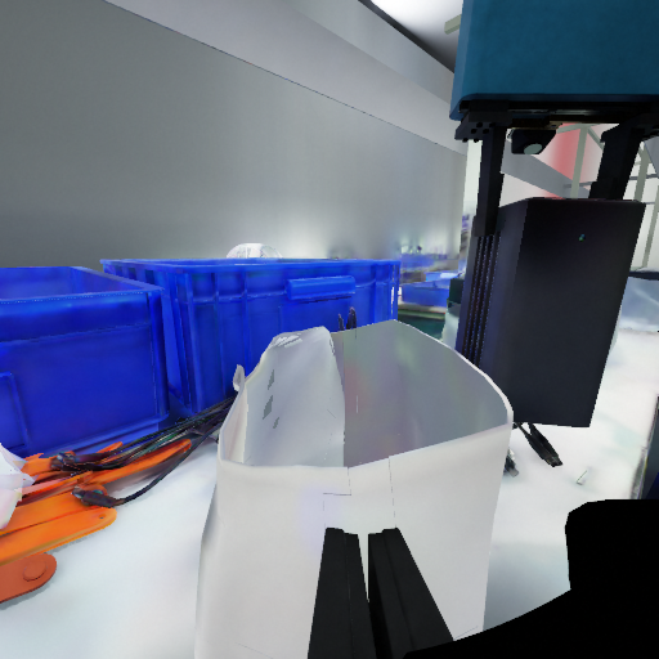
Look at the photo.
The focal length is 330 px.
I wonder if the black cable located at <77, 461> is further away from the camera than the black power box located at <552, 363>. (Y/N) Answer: Y
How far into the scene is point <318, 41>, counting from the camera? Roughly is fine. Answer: 102 cm
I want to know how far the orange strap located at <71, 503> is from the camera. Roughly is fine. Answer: 25 cm
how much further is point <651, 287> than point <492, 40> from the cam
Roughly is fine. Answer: 60 cm
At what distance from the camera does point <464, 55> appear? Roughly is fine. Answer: 21 cm
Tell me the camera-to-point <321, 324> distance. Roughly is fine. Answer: 48 cm
